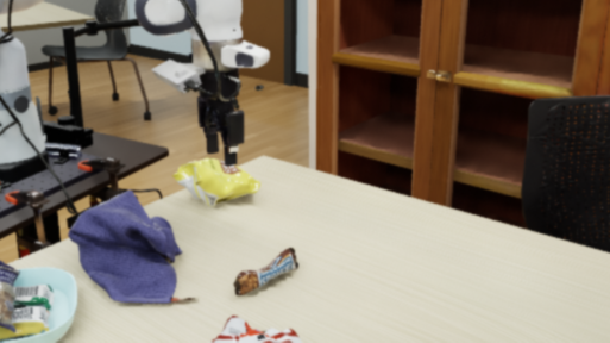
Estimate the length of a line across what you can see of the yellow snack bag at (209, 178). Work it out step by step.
Physical size ≈ 12.8 cm
Edges: (182, 165), (241, 195)
Apparent size = sqrt((241 - 182)^2 + (195 - 165)^2) = 66 px
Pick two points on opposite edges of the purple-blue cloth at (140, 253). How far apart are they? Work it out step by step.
Physical size ≈ 14.5 cm
Edges: (89, 277), (174, 238)
Apparent size = sqrt((174 - 89)^2 + (277 - 238)^2) = 94 px
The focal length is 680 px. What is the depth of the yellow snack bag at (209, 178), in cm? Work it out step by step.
Distance = focal length * physical size / apparent size = 680 * 12.8 / 66 = 131.9 cm
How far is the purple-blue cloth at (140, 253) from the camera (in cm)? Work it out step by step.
Distance = focal length * physical size / apparent size = 680 * 14.5 / 94 = 104.9 cm
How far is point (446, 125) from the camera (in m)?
2.01
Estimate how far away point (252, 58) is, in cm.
112.2
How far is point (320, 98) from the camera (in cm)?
230.9
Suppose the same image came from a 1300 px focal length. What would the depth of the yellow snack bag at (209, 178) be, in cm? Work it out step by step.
Distance = focal length * physical size / apparent size = 1300 * 12.8 / 66 = 252.1 cm
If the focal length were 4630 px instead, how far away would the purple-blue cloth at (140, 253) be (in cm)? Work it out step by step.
Distance = focal length * physical size / apparent size = 4630 * 14.5 / 94 = 714.2 cm
